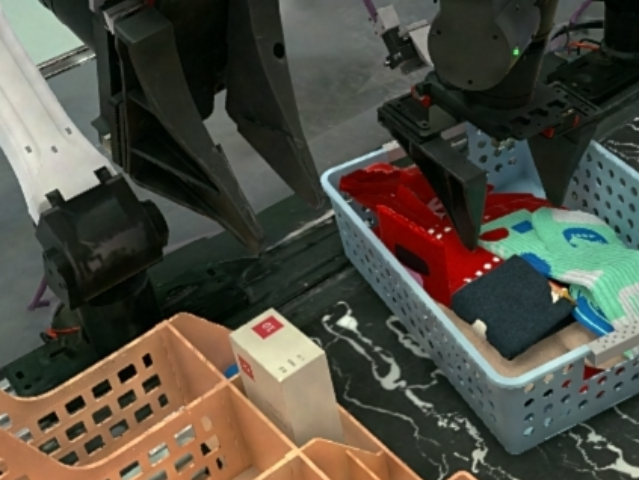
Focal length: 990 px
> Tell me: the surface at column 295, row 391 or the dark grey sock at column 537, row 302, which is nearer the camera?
The surface at column 295, row 391.
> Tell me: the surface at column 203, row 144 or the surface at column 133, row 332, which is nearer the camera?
The surface at column 203, row 144.
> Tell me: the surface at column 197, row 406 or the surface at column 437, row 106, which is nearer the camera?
The surface at column 197, row 406.
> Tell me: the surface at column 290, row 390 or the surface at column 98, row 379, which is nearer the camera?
The surface at column 290, row 390.
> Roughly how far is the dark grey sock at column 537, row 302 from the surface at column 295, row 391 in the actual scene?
Approximately 205 millimetres.
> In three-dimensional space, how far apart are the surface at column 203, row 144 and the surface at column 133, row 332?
Approximately 367 millimetres.
